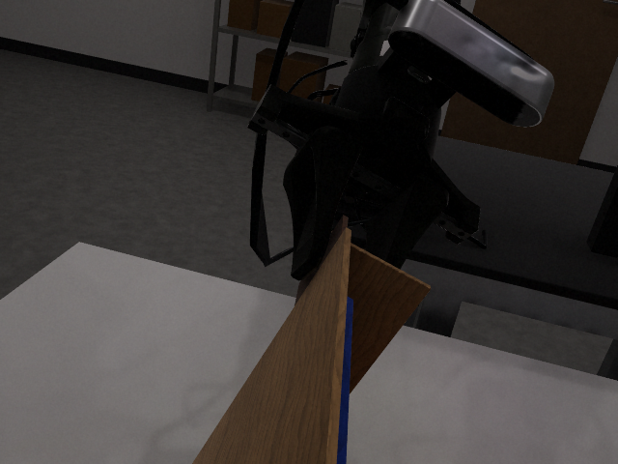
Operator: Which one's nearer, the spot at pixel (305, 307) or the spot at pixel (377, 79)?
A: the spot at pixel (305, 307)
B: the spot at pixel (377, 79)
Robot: A
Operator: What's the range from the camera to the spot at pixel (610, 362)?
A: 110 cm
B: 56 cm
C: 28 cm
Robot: A
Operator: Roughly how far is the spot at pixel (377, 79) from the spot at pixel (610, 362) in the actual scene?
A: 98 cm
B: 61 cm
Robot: A
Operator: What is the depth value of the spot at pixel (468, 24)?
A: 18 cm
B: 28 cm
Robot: B
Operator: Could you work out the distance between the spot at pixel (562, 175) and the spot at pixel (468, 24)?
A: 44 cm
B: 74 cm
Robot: B
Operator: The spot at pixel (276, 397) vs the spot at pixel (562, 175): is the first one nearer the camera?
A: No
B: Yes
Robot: B
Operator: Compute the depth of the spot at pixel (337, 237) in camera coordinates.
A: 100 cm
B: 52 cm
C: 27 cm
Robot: C
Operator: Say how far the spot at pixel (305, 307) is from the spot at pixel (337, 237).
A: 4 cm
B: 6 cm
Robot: A
